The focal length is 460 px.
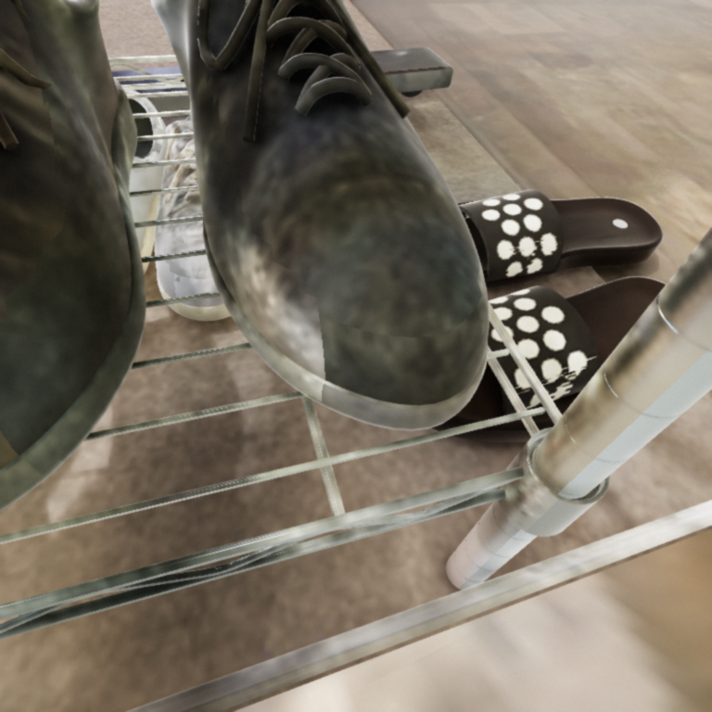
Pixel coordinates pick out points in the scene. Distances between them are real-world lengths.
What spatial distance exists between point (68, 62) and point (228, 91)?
7.3 cm

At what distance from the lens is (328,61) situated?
0.148 m

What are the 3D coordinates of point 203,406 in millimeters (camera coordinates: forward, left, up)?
(339, 113, -37)

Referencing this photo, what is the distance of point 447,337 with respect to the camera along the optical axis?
0.139 m

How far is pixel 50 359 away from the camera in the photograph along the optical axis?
0.135m

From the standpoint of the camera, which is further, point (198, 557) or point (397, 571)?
point (397, 571)

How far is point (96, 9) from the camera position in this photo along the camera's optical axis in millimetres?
202

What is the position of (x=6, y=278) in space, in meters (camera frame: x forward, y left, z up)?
(0.129, 0.098, 0.022)

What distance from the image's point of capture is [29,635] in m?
0.246

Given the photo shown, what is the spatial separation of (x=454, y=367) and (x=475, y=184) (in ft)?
1.535

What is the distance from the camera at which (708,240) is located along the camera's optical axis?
9.0 centimetres

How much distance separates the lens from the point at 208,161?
169mm

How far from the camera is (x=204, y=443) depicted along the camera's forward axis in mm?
321

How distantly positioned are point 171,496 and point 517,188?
0.533 meters

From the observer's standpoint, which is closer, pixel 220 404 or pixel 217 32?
pixel 217 32

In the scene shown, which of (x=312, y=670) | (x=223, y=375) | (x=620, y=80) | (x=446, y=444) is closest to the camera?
(x=312, y=670)

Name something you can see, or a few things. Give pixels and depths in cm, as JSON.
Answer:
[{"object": "wire shoe rack", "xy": [636, 375], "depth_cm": 11.1}, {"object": "dark trainer", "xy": [376, 251], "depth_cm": 13.9}, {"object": "slide sandal", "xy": [531, 235], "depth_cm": 41.2}]

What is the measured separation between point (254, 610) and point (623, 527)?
241 millimetres
